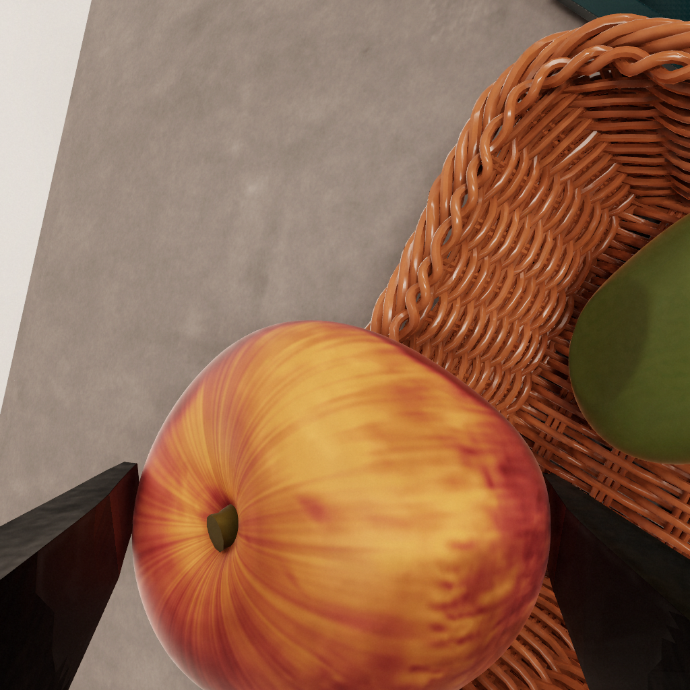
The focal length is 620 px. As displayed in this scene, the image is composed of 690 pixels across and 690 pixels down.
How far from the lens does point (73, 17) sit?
1.566ft

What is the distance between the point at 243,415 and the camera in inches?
3.85

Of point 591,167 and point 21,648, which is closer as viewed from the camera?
point 21,648

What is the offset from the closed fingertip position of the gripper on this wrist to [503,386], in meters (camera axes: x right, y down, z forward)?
(0.056, -0.017, 0.089)

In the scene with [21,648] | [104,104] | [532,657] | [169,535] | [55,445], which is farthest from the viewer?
[104,104]

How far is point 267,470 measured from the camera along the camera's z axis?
9.0 cm

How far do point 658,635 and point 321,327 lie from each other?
0.068 metres

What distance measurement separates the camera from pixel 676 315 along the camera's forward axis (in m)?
0.150

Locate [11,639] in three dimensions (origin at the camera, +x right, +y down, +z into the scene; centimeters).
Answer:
(-4.6, 4.0, 8.5)

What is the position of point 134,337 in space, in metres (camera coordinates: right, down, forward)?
(-0.128, -0.004, 0.375)

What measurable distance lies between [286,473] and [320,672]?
27 millimetres

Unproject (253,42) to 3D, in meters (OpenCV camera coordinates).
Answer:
(-0.053, -0.175, 0.357)

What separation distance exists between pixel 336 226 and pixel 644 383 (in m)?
0.175

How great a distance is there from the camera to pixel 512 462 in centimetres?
10.7

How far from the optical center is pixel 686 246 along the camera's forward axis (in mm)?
154

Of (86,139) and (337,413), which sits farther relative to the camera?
(86,139)

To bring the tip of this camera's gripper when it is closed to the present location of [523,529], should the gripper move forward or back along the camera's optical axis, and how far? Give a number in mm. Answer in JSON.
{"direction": "back", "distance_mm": 24}

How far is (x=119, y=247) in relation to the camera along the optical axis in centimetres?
40.1

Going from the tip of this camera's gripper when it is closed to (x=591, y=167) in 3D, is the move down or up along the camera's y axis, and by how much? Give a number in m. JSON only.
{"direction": "up", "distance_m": 0.088}

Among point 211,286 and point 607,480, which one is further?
point 211,286

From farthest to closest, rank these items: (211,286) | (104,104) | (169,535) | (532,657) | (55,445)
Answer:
(104,104) → (55,445) → (211,286) → (532,657) → (169,535)

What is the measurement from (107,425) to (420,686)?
0.328 m

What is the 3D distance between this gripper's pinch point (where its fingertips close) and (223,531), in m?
0.033

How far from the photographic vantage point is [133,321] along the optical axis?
1.241 ft

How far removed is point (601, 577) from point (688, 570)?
0.042 feet

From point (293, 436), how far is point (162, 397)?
27.8cm

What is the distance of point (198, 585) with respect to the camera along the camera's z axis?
0.099m
